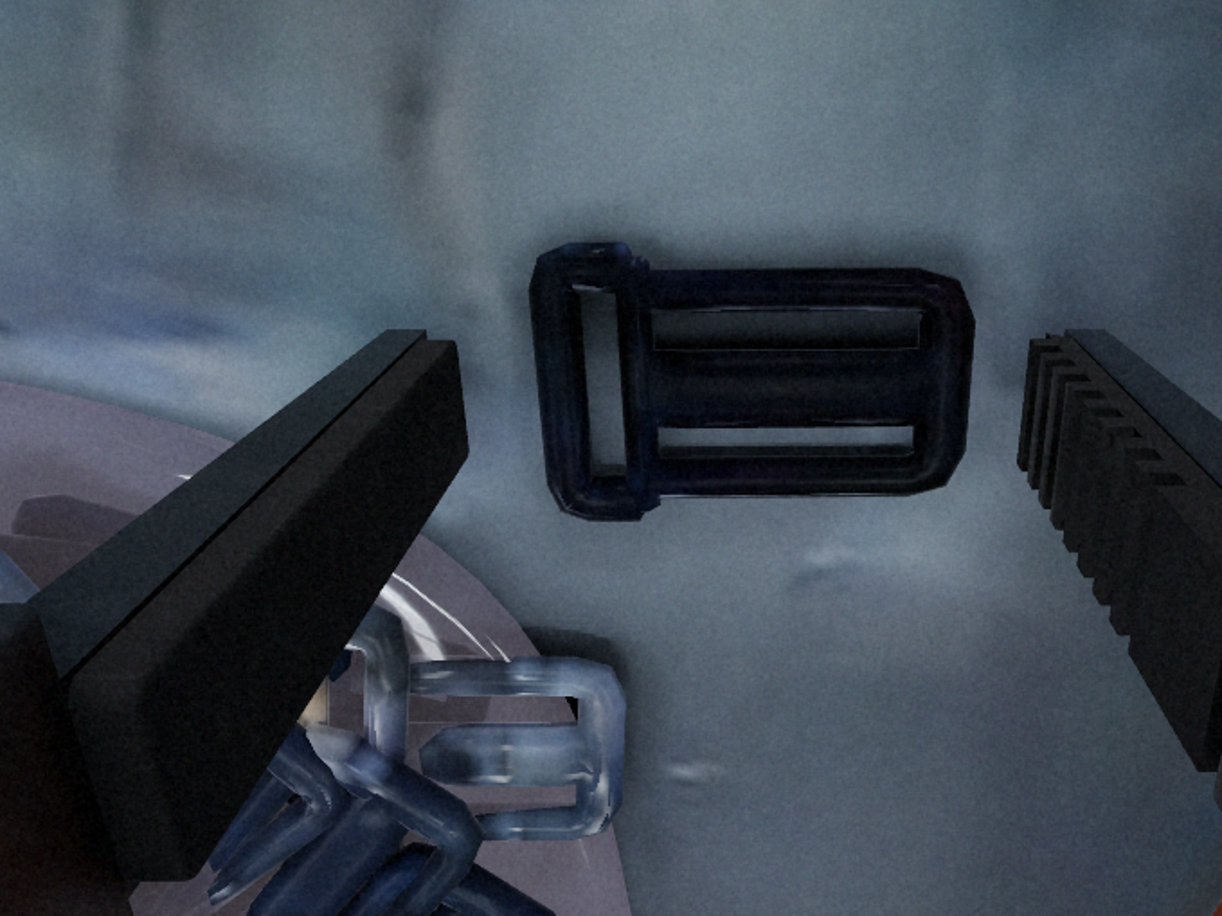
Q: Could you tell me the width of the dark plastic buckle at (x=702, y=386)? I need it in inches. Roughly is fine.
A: Approximately 1in.
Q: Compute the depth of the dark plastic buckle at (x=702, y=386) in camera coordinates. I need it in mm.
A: About 105mm from the camera.
